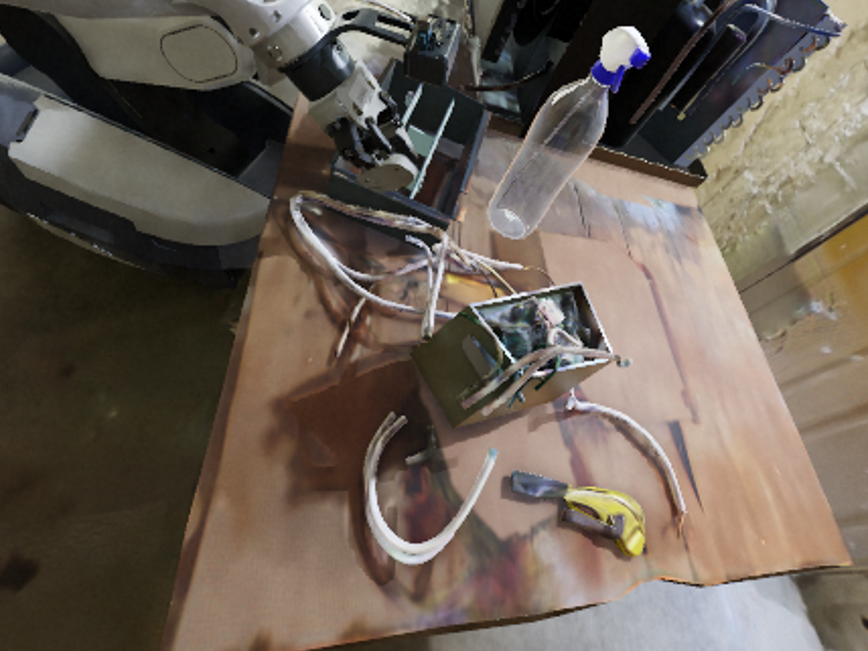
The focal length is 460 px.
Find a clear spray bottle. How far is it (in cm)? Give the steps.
Location: (542, 163)
Endpoints: (499, 231), (598, 82)
Apparent size = sqrt((598 - 499)^2 + (231 - 82)^2) = 179 px
Real size ≈ 23.1 cm
Depth = focal length * real size / apparent size = 460 * 23.1 / 179 = 59.4 cm
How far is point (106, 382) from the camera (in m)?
1.03
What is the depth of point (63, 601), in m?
0.83
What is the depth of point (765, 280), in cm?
160.8
